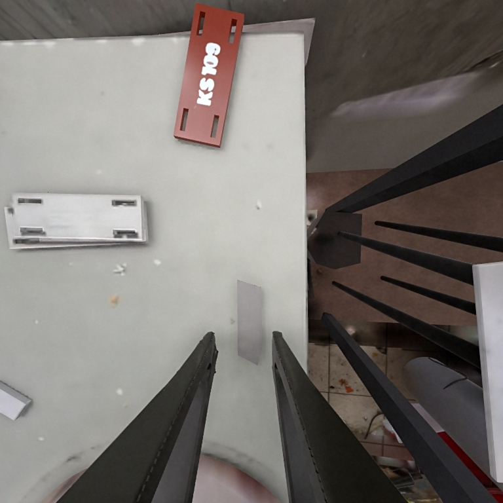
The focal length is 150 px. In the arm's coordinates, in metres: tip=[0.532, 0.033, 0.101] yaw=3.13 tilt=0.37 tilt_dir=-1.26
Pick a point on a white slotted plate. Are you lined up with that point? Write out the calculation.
White slotted plate: at (16, 244)
Spot straight below the gripper: (246, 329)
Gap right in the image ≈ -0.141 m
Gap up in the image ≈ 0.054 m
Image right, in the arm's axes = (cos(yaw), sin(yaw)) = (cos(3.13), sin(3.13)) = (-1.000, 0.012)
Image up, in the arm's axes = (-sin(yaw), cos(yaw)) = (-0.012, -1.000)
Move = gap right × image right + gap up × image up = -0.141 × (-1.000, 0.012) + 0.054 × (-0.012, -1.000) = (0.140, -0.056) m
Goal = tip + move = (0.532, 0.033) + (0.140, -0.056) = (0.672, -0.023) m
Length of the move = √(0.140² + (-0.056)²) = 0.151 m
Lined up (within 0.02 m)? 0.151 ≥ 0.02, so no
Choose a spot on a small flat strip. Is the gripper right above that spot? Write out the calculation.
Small flat strip: at (248, 312)
Spot straight below the gripper: (246, 329)
Gap right in the image ≈ 0.002 m
Gap up in the image ≈ 0.011 m
Image right, in the arm's axes = (cos(yaw), sin(yaw)) = (cos(3.13), sin(3.13)) = (-1.000, 0.012)
Image up, in the arm's axes = (-sin(yaw), cos(yaw)) = (-0.012, -1.000)
Move = gap right × image right + gap up × image up = 0.002 × (-1.000, 0.012) + 0.011 × (-0.012, -1.000) = (-0.002, -0.011) m
Goal = tip + move = (0.532, 0.033) + (-0.002, -0.011) = (0.530, 0.022) m
Length of the move = √((-0.002)² + (-0.011)²) = 0.011 m
Lined up (within 0.02 m)? 0.011 < 0.02, so yes
